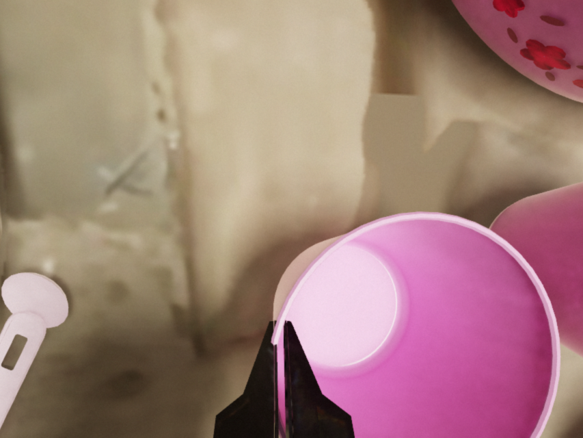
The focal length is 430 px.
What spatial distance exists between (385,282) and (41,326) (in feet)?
0.45

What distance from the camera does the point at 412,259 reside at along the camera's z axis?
16.3 cm

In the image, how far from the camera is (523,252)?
16.0 cm

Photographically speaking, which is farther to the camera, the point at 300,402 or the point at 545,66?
the point at 545,66

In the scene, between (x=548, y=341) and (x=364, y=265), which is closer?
(x=548, y=341)

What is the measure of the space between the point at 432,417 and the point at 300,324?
5.8 centimetres

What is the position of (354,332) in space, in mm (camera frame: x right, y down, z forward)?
(26, 48, 180)

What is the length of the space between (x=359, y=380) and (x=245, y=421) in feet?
0.34

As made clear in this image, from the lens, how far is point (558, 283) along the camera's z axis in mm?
139

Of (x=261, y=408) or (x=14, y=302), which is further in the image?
(x=14, y=302)

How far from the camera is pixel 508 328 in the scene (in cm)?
13.2

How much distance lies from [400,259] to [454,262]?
0.100 feet

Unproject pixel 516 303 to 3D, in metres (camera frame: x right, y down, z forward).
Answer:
(0.065, 0.024, 0.127)

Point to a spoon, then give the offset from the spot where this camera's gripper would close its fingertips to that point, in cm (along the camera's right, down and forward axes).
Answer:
(37, 311), offset (-9.6, 0.8, 4.5)

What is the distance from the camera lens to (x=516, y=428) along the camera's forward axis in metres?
0.12

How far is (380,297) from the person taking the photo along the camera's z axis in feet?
0.60

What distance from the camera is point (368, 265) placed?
18.1 cm

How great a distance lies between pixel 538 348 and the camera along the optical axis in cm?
12.3
